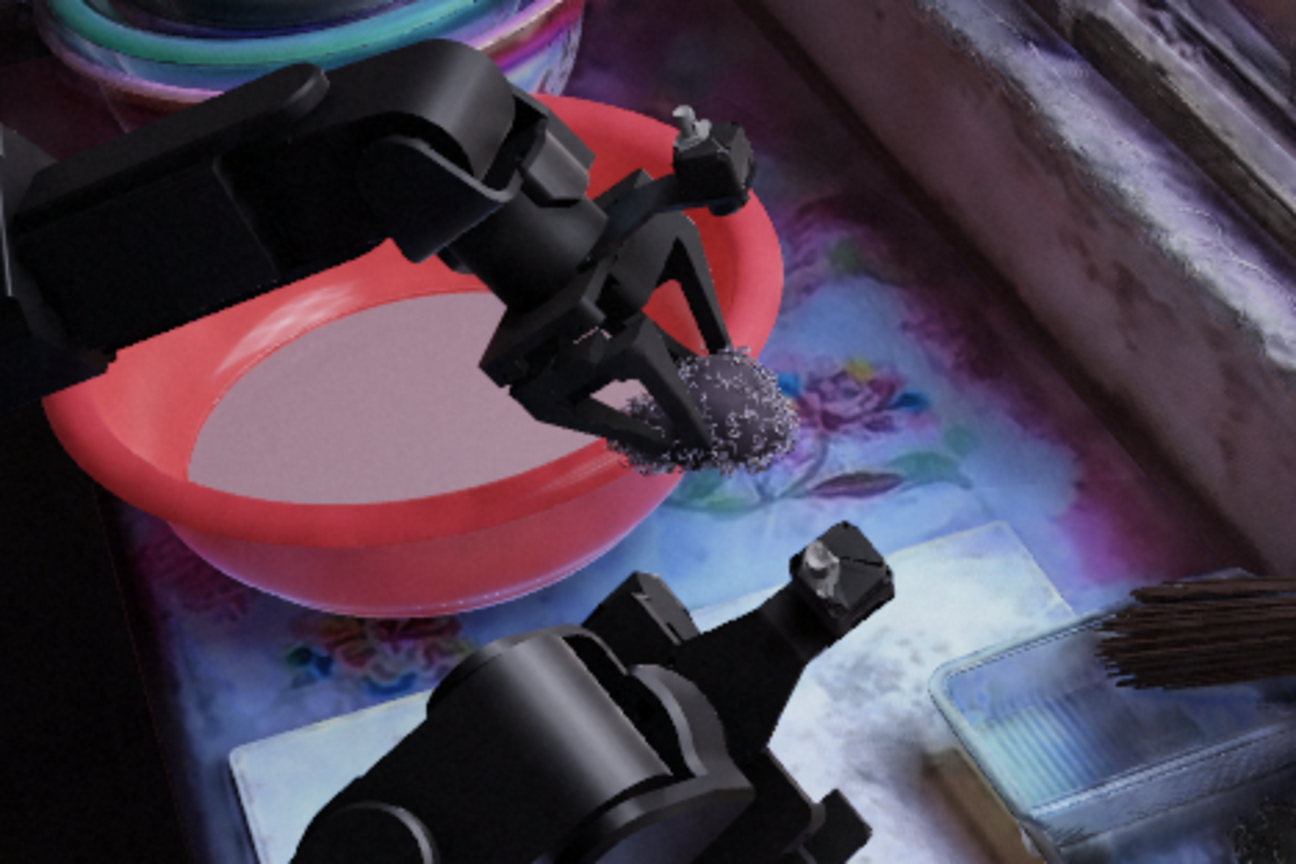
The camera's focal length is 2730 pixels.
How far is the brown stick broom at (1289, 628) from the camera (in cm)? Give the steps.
True size ≈ 4.1 cm
Endpoints: (1285, 576), (1294, 675)
Size in the image = √((1294 - 1285)² + (675 - 576)²) = 99 px
Depth = focal length × true size / size in the image = 2730 × 4.1 / 99 = 113.1 cm
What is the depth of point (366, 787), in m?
0.833
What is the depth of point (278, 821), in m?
1.233
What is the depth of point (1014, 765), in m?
1.186
